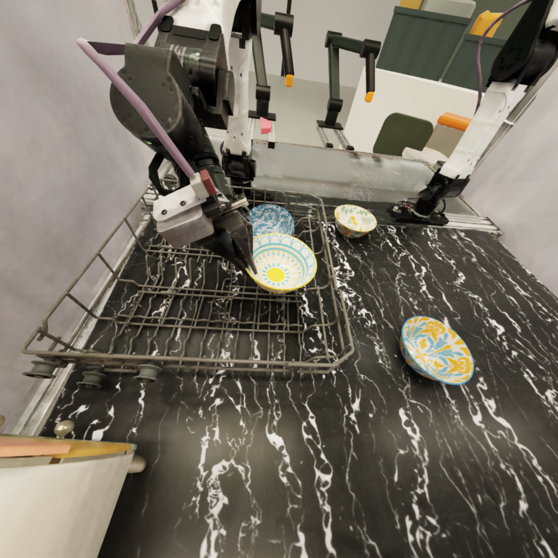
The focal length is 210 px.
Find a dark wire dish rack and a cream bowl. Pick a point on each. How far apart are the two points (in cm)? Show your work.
Dark wire dish rack: at (44, 365), depth: about 25.0 cm
Cream bowl: at (365, 220), depth: about 62.1 cm
Offset across the image: about 60.8 cm
Depth offset = 62.1 - 25.0 = 37.1 cm
Distance = sqrt(offset across the image^2 + depth offset^2) = sqrt(60.8^2 + 37.1^2) = 71.2 cm
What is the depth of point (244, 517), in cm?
25.6
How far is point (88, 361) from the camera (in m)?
0.283
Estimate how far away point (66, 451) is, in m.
0.145
